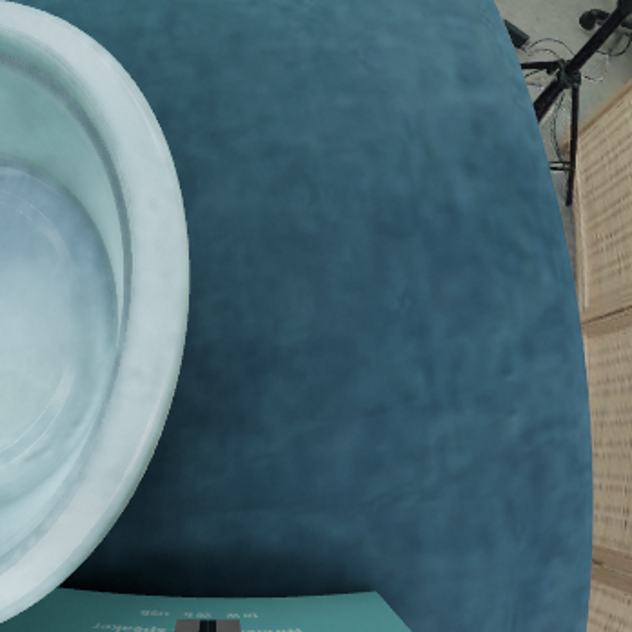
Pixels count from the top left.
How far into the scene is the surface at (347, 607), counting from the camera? 19.8 centimeters.
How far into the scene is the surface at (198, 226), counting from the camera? 23.6 centimeters.
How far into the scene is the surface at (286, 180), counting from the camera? 24.8 centimeters.
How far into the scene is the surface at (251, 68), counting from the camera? 25.8 centimeters.
